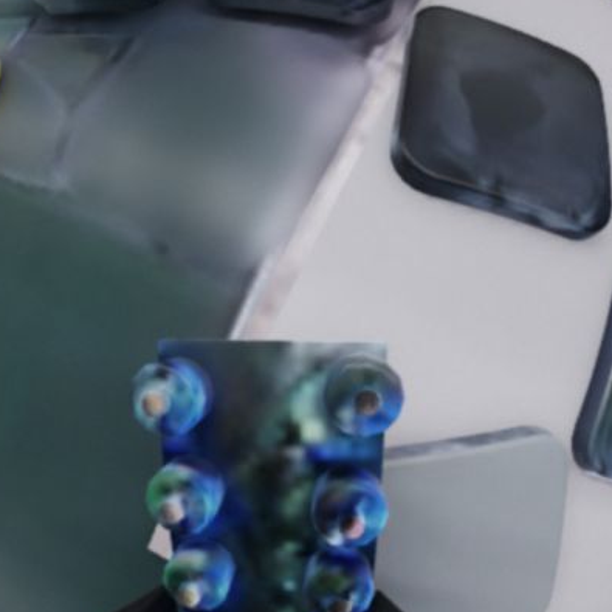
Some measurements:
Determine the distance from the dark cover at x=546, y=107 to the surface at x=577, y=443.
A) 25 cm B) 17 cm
B
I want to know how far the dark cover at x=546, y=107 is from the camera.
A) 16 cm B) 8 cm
A
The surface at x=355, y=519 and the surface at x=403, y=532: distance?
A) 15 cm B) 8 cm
B
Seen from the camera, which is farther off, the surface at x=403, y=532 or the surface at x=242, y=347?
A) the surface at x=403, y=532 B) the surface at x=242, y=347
A
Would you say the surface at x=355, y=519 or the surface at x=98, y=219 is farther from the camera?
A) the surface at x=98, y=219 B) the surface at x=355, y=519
A
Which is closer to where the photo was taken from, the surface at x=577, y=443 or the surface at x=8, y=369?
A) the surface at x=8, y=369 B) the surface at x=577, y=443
B
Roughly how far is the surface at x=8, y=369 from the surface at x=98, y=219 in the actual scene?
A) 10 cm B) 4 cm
A
